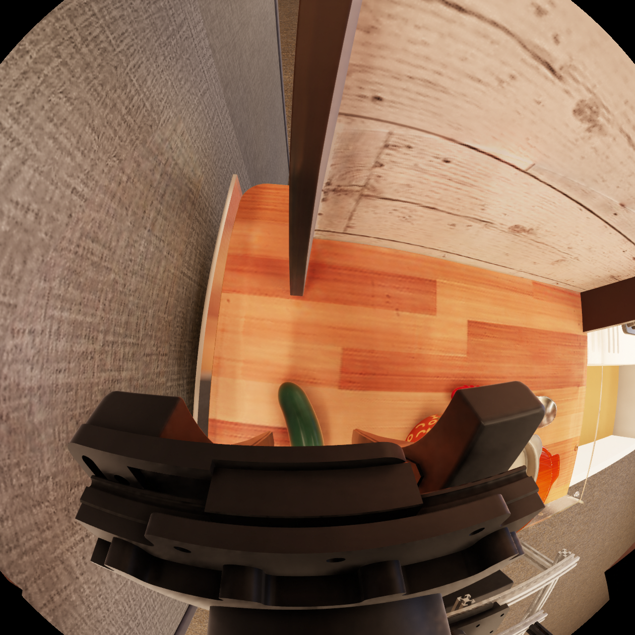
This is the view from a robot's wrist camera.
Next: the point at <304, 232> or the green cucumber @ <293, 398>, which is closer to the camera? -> The point at <304, 232>
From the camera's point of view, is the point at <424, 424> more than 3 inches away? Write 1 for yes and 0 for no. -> 1
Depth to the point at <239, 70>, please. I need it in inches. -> ~8.6 inches
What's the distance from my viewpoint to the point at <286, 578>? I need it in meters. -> ~0.030 meters
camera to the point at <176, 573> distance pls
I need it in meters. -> ~0.027 meters
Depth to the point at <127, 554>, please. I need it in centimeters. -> ~2.4 centimeters
